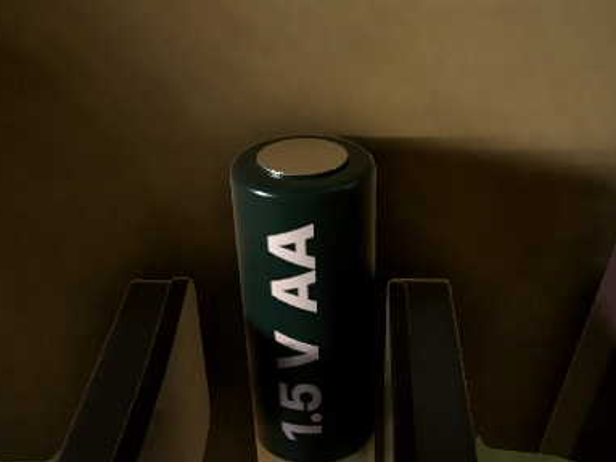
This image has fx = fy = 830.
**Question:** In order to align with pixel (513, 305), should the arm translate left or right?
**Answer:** From what I can see, right.

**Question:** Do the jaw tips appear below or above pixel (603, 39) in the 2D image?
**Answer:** The jaw tips appear below pixel (603, 39) in the 2D image.

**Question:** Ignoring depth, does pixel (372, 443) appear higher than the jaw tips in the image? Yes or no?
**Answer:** No.

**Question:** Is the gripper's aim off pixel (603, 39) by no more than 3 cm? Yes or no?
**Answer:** no

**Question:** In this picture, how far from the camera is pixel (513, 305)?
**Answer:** I'd say 10 cm.

